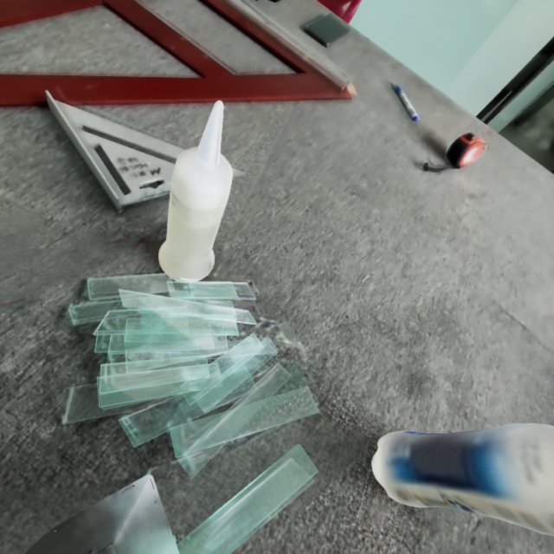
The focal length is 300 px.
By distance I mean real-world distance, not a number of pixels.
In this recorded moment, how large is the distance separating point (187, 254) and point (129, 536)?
22.6 centimetres

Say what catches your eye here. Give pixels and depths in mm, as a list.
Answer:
- glass strip [225, 537]: 212 mm

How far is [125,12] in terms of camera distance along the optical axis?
50.6 centimetres

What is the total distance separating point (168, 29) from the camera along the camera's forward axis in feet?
1.715

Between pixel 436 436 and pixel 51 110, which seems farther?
pixel 51 110

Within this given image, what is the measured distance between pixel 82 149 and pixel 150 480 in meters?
0.360

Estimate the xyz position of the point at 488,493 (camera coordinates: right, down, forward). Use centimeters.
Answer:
(13.7, 14.0, 19.6)

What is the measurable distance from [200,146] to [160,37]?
45.1 centimetres

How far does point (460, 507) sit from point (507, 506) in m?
0.051

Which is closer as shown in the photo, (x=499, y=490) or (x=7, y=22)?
(x=499, y=490)

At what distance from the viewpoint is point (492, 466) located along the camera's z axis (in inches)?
7.64

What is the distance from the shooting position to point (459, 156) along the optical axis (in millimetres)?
609

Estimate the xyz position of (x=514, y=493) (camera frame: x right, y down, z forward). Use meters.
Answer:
(0.141, 0.129, 0.181)

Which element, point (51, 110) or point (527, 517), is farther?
point (51, 110)

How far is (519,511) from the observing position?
7.10 inches

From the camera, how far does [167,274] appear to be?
32.1 centimetres

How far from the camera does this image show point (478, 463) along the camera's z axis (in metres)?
0.205

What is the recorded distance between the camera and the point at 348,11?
1.310 meters
